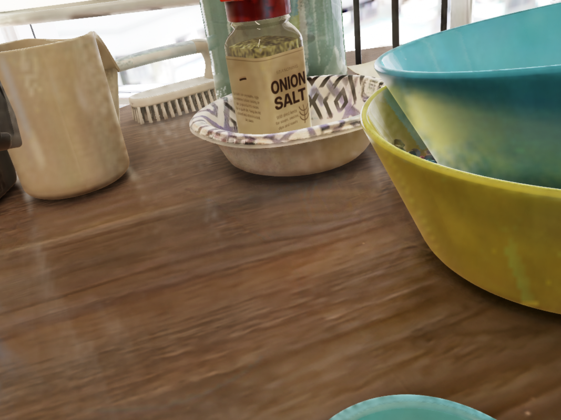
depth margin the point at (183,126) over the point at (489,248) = 29.3 cm
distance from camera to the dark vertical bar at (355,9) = 53.4 cm
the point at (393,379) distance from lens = 16.7 cm
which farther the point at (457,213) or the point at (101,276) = the point at (101,276)
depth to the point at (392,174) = 19.0 cm
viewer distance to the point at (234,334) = 19.6 cm
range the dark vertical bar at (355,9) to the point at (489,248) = 43.6 cm
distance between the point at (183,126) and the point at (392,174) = 30.9 cm
